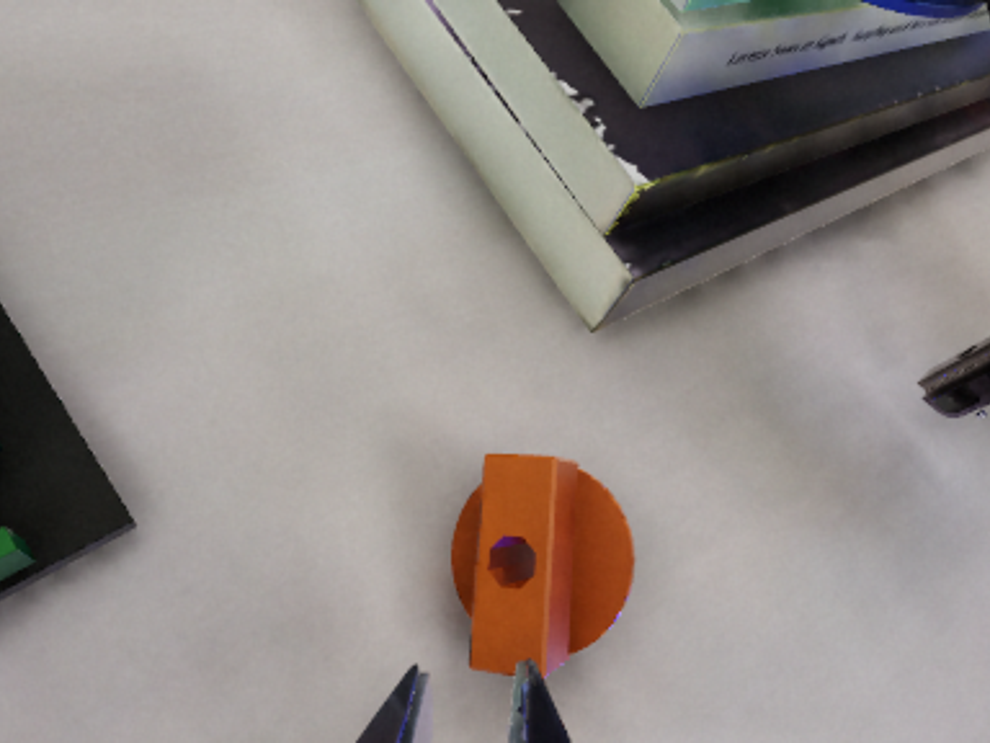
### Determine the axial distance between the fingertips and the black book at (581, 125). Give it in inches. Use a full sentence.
The approach-axis offset between the TCP and the black book at (581, 125) is 3.8 inches.

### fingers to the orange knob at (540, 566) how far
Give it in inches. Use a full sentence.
From the end effector fingertips to the orange knob at (540, 566) it is 1.1 inches.

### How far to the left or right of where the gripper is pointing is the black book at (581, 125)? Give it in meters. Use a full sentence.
To be in line with the black book at (581, 125), the fingertips should slide 0.026 meters to the right.

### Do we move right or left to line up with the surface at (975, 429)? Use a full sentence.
With the gripper as reference, the surface at (975, 429) sits to the right.

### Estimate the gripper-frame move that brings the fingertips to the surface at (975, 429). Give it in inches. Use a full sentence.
Go 6.9 inches to the right, 0.9 inches down and 5.0 inches forward.

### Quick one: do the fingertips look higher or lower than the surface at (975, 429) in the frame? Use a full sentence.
The fingertips are lower in the frame.

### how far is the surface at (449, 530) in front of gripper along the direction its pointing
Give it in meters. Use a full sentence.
Moving straight along its axis, the tool tip reaches the level of the surface at (449, 530) after 0.052 meters.

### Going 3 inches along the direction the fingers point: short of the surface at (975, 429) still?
yep

